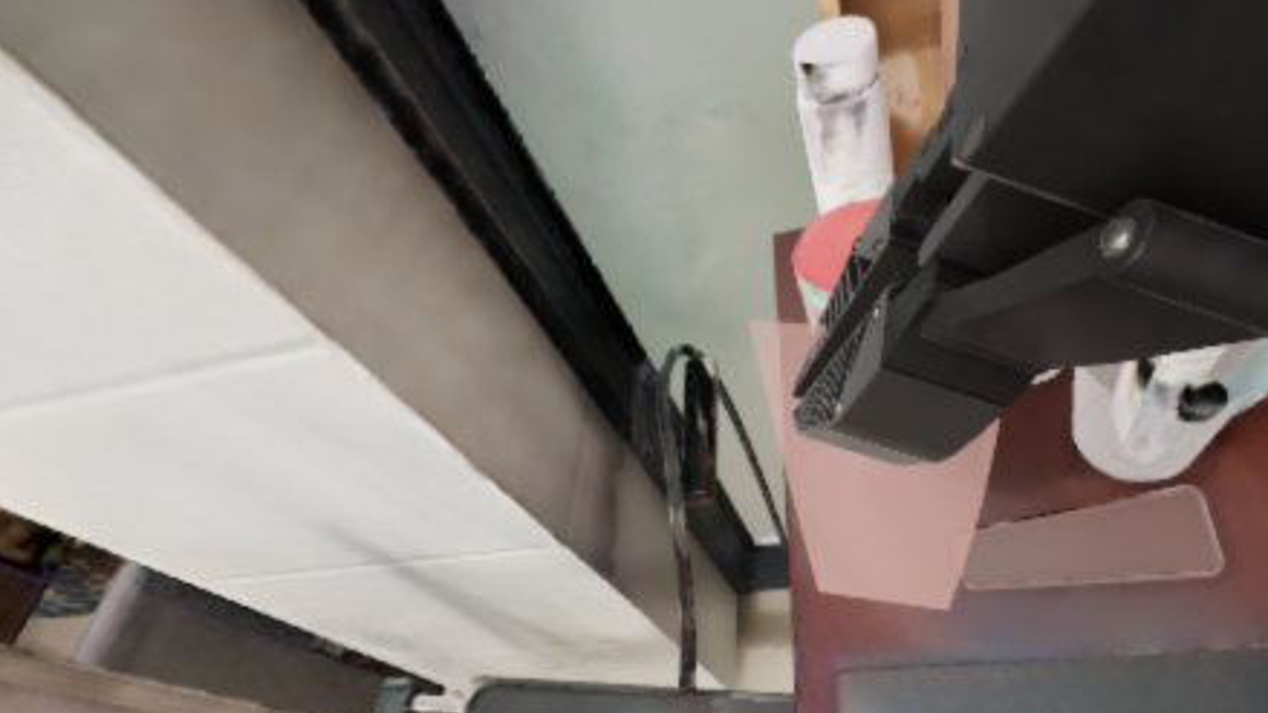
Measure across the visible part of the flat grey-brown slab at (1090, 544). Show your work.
Physical span ~ 4.0 cm
Endpoints: (1087, 505), (1094, 582)
Span in pixels = sqrt((1094 - 1087)**2 + (582 - 505)**2) = 77 px
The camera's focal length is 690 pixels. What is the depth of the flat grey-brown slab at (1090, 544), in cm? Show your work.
Depth = focal length * physical span / span in pixels = 690 * 4.0 / 77 = 35.8 cm
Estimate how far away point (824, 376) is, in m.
0.173
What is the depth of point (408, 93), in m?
0.447
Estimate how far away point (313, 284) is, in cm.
38.8
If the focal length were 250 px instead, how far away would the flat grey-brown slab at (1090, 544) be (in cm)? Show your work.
Depth = focal length * physical span / span in pixels = 250 * 4.0 / 77 = 13.0 cm
